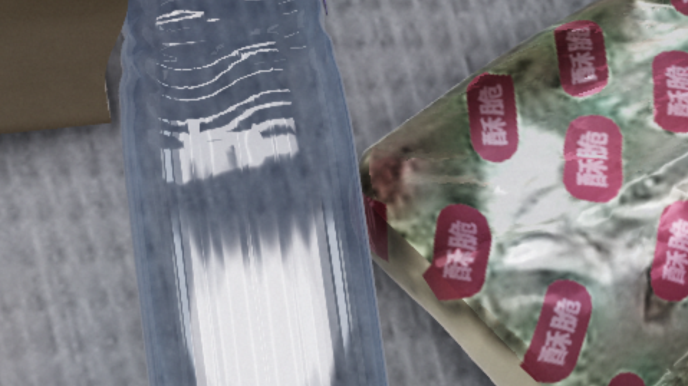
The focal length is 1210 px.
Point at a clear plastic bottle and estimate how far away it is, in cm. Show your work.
Location: (223, 287)
Opposite edges: (133, 256), (367, 227)
Size in pixels = sqrt((367 - 133)^2 + (256 - 227)^2) = 236 px
Physical size ≈ 5.3 cm
Depth = focal length * physical size / size in pixels = 1210 * 5.3 / 236 = 27.2 cm
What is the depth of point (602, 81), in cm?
30.6
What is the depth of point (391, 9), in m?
0.332
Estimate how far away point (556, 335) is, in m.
0.281
